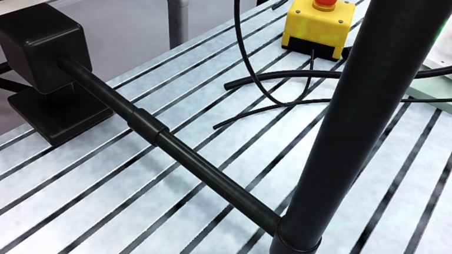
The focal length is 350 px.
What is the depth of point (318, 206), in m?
0.162
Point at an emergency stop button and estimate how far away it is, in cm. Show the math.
Pixel: (333, 17)
Edges: (286, 18), (348, 33)
Apparent span = √((348 - 286)² + (33 - 18)²) = 64 px
True span ≈ 7.5 cm
Distance = focal length × true span / apparent span = 350 × 7.5 / 64 = 41.0 cm
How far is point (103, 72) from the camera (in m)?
1.639
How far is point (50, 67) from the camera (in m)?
0.277
